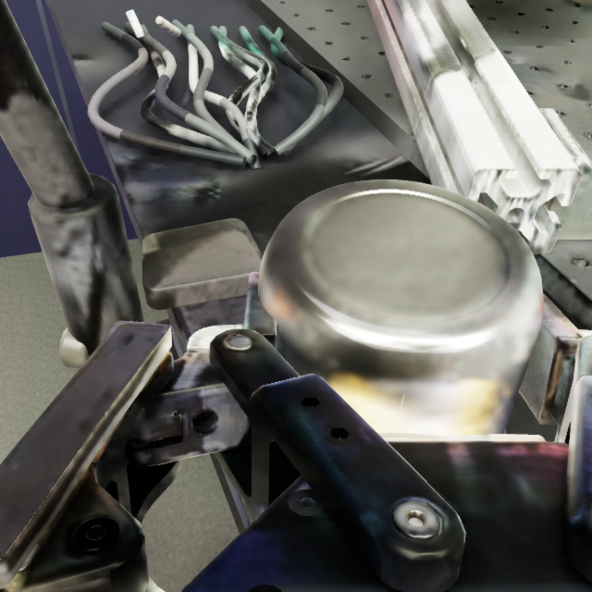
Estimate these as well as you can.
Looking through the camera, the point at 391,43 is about 36.3 cm away.
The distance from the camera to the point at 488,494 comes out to 8.9 cm.
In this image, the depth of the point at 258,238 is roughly 27.2 cm.
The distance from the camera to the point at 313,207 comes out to 15.5 cm.
